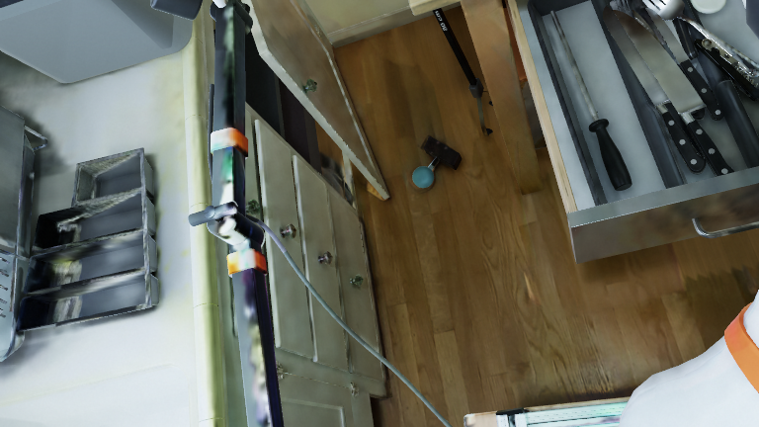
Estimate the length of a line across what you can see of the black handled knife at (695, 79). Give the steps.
True size ~ 20.4 cm
Opposite edges: (653, 10), (721, 120)
Apparent size = sqrt((721 - 653)**2 + (120 - 10)**2) = 129 px
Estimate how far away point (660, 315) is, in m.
1.521
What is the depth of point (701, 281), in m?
1.519
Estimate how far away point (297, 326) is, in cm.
118.9
